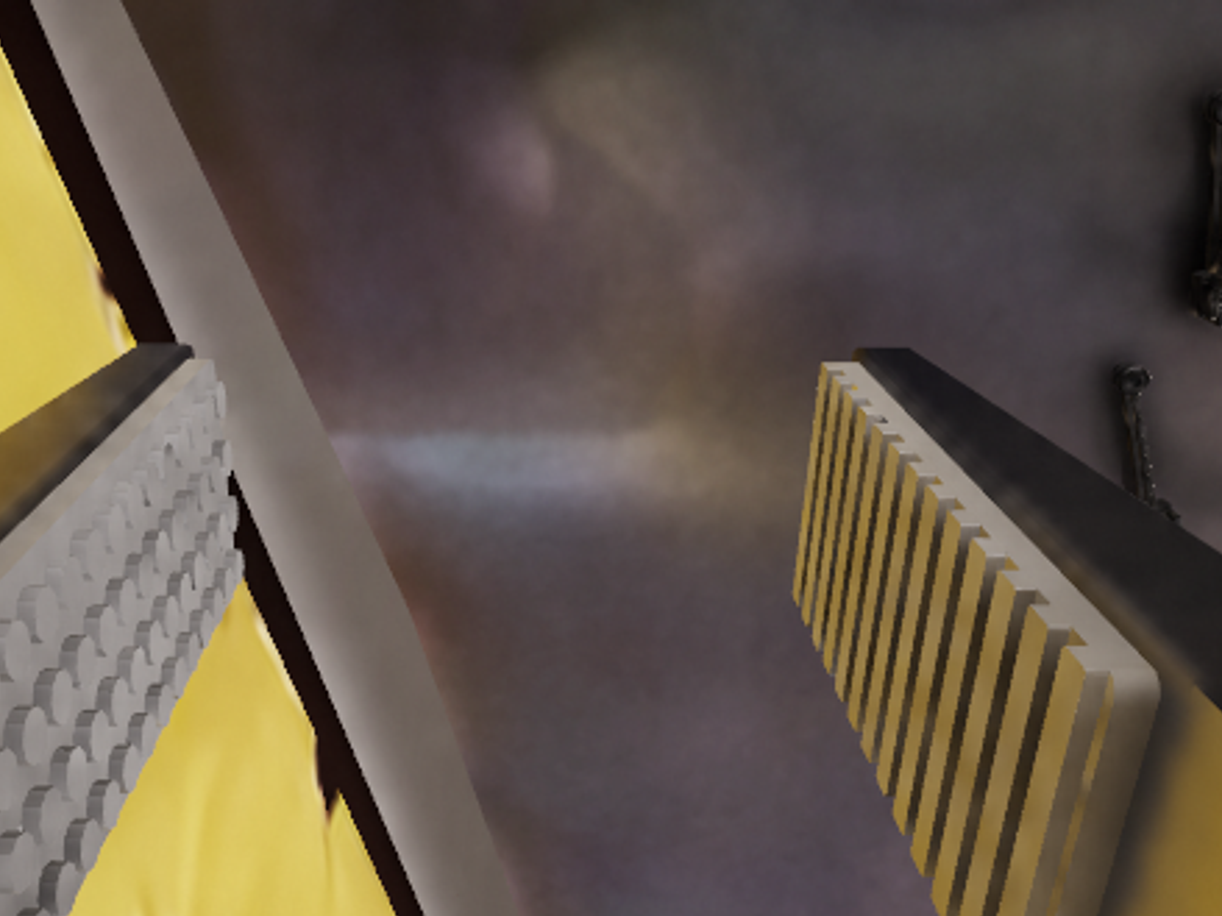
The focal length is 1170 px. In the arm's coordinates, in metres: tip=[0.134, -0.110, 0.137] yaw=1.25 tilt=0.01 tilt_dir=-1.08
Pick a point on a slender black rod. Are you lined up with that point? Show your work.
Slender black rod: at (1201, 304)
Spot straight below the gripper: (533, 191)
Error right in the picture ≈ 0.151 m
Error up in the picture ≈ -0.024 m
Picture right, in the arm's axes = (cos(yaw), sin(yaw)) = (cos(1.25), sin(1.25)) = (0.315, 0.949)
Picture up, in the arm's axes = (-sin(yaw), cos(yaw)) = (-0.949, 0.315)
Move = error right × picture right + error up × picture up = 0.151 × (0.315, 0.949) + (-0.024) × (-0.949, 0.315) = (0.070, 0.136) m
Target = tip + move = (0.134, -0.110) + (0.070, 0.136) = (0.204, 0.026) m
Length of the move = √(0.070² + 0.136²) = 0.153 m
Lined up (within 0.02 m)? 0.153 ≥ 0.02, so no
